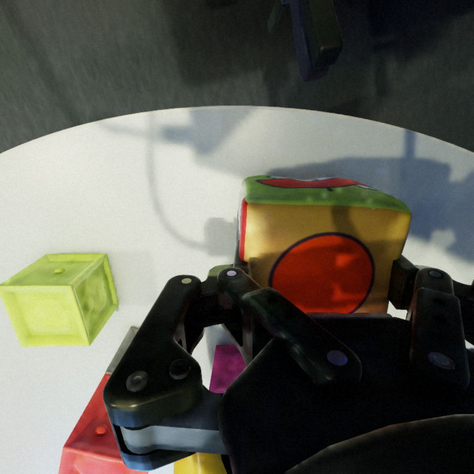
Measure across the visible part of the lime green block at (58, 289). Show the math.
Actual size ≈ 7.5 cm
Edges: (58, 253), (60, 346)
Apparent size = √((60 - 58)² + (346 - 253)²) = 93 px
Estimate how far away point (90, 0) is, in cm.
77.4
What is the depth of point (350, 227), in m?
0.122
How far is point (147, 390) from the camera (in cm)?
6.6
